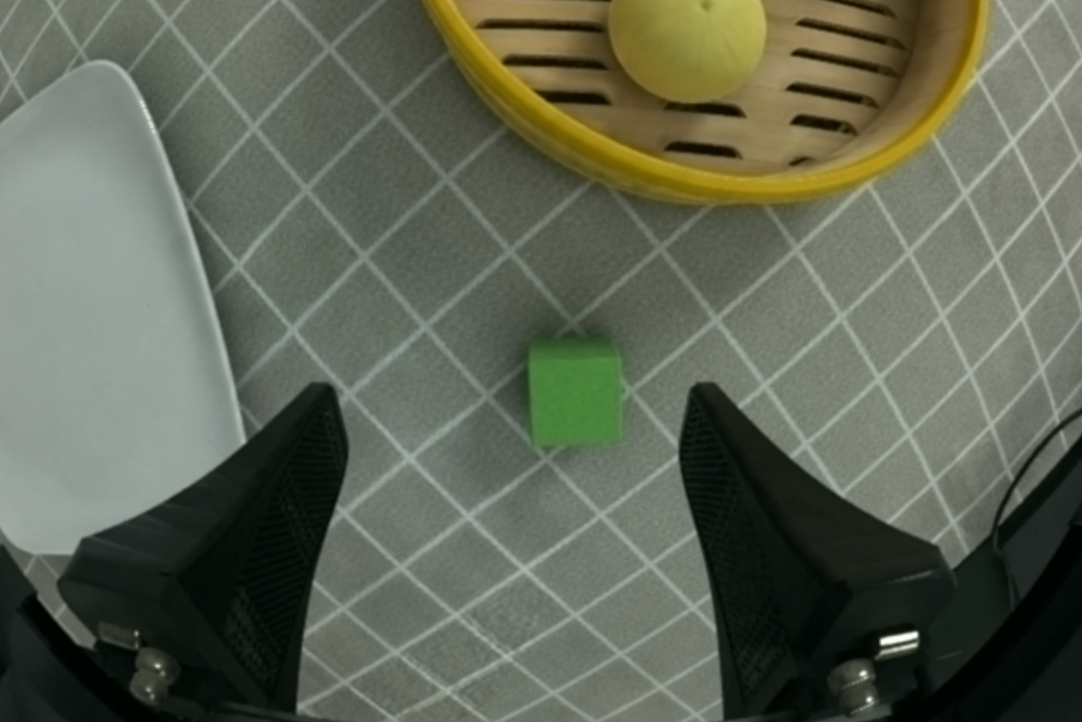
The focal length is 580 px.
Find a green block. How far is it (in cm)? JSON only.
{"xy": [560, 408], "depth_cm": 21.2}
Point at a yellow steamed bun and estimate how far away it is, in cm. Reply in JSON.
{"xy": [691, 14], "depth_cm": 15.3}
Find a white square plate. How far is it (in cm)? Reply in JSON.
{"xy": [105, 279], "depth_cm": 23.1}
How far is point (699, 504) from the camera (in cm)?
11.7
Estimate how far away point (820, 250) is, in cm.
23.0
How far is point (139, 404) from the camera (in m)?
0.245
